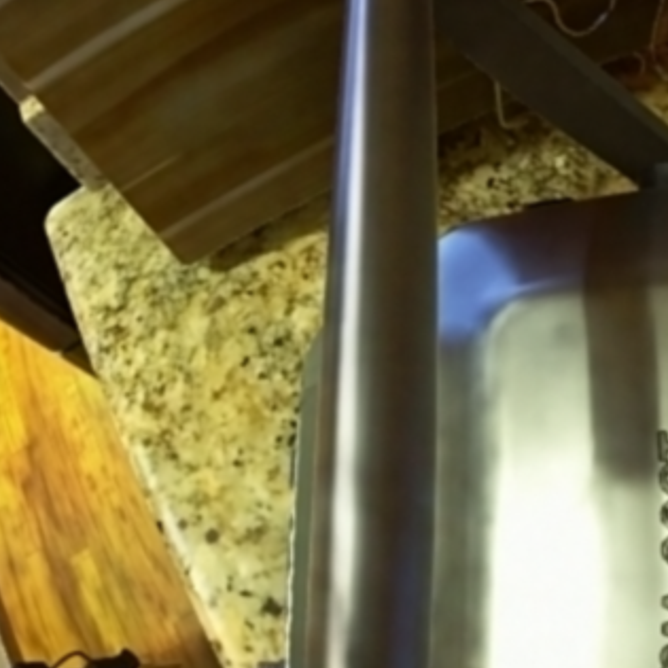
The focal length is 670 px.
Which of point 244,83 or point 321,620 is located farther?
point 244,83

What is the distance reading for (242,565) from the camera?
14.47 inches

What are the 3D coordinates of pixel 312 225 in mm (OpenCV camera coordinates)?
(-14, -73, 444)

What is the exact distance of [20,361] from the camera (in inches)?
61.03

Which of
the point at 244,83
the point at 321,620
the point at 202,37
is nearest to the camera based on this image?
the point at 321,620

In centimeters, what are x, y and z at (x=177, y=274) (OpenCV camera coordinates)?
(-10.8, -4.3, 45.2)

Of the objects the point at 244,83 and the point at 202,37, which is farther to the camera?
the point at 244,83

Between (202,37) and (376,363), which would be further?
(202,37)

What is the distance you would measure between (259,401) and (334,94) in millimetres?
187

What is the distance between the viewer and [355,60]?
13.1 cm

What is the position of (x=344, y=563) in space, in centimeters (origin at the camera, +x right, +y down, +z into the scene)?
(0.1, 3.4, 9.4)

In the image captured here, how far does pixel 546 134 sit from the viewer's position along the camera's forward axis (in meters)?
0.44

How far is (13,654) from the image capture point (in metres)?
0.43

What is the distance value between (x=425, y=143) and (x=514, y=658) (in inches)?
5.77

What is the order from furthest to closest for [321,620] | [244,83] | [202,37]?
[244,83]
[202,37]
[321,620]

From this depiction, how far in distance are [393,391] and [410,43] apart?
7.5cm

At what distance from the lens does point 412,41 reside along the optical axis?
0.13m

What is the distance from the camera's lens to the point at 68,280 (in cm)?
47.3

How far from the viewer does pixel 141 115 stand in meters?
0.31

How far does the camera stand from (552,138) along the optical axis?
17.16 inches

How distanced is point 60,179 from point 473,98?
0.33 m

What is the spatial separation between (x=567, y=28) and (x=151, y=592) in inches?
49.57

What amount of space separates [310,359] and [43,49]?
7.56 inches
